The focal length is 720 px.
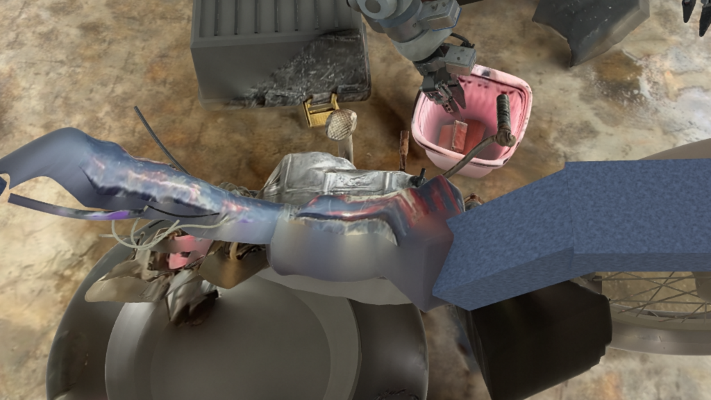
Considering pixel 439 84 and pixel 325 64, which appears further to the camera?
pixel 325 64

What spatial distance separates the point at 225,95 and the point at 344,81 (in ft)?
0.81

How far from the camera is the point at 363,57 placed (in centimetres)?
141.3

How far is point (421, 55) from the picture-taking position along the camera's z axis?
119.1 cm

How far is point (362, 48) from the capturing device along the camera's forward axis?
4.562 ft

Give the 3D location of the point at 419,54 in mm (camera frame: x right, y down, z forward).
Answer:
(106, -240, 1189)

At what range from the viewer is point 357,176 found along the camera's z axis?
38.54 inches

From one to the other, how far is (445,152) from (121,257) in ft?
1.92

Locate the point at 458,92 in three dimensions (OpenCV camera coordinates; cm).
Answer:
(18.6, -19.5, 130.5)

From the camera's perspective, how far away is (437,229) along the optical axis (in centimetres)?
79.4

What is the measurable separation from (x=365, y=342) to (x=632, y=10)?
2.980 feet

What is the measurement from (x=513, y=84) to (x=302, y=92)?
423mm

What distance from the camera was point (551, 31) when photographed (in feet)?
5.09

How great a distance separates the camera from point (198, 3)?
1.41 metres

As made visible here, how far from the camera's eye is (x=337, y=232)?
32.37 inches

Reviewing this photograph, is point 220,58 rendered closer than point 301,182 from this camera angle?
No

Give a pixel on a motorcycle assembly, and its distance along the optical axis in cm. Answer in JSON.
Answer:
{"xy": [400, 248], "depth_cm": 79.4}

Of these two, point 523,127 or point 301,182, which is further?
point 523,127
